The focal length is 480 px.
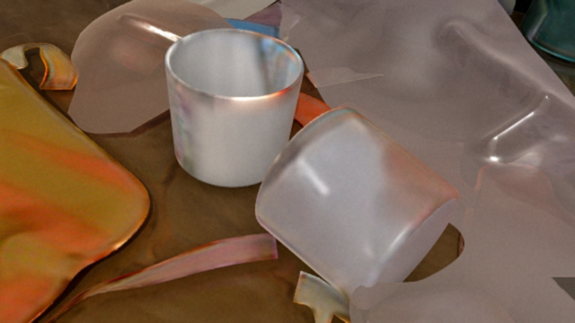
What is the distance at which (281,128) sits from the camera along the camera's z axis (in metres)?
0.154

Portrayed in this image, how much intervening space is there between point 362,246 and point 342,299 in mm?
26

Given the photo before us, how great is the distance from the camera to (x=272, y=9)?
0.266m

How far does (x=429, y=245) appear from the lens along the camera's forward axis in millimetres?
135

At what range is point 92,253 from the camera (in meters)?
0.129

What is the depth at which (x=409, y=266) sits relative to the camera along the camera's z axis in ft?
0.436

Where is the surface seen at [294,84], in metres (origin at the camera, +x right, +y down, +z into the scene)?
(0.002, -0.023, 0.146)

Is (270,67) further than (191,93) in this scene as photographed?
Yes

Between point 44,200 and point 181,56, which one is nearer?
point 44,200

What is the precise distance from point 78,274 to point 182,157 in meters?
0.049

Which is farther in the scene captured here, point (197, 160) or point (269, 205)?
point (197, 160)

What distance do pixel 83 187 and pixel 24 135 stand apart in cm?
3.1

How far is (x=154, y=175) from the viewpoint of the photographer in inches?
6.45

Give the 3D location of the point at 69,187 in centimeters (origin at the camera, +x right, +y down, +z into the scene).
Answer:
(-6.6, 0.8, 14.6)

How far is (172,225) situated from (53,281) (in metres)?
0.037

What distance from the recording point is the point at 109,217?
14.0cm

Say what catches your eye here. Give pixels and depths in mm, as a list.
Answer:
- curled offcut [65,79]: 194 mm
- white cylindrical container [218,90]: 181 mm
- pinkish offcut [188,263]: 135 mm

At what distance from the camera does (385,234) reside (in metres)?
0.109
